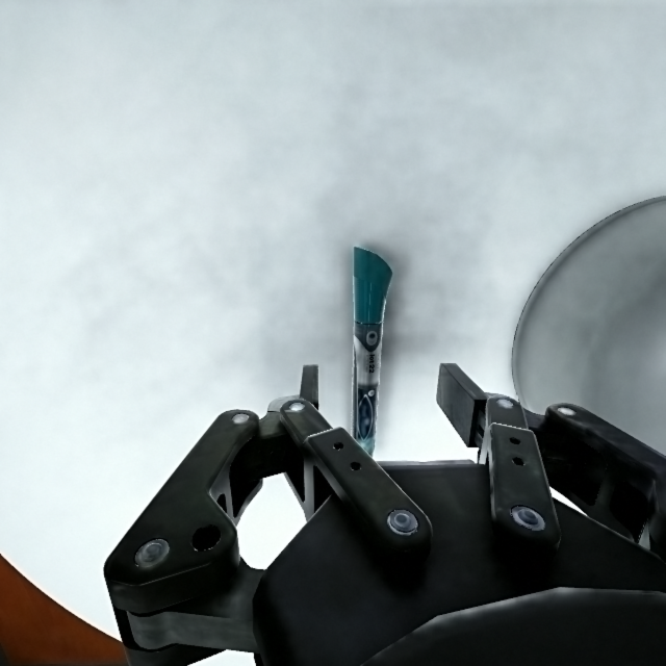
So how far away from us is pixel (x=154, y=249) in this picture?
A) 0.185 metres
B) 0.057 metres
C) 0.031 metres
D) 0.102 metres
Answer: A
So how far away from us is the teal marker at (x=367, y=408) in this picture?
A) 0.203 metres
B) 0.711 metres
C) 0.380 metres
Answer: A
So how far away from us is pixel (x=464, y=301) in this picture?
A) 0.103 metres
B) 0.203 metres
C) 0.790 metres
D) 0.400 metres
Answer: B
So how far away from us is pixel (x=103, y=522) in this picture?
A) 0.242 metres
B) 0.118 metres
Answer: A
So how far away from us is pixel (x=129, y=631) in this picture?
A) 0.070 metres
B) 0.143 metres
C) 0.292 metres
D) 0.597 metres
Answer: A
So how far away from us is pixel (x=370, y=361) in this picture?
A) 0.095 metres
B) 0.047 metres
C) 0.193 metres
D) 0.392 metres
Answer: C
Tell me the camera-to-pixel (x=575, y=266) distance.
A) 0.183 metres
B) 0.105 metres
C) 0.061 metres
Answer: A
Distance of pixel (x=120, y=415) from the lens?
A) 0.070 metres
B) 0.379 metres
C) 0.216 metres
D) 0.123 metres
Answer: C
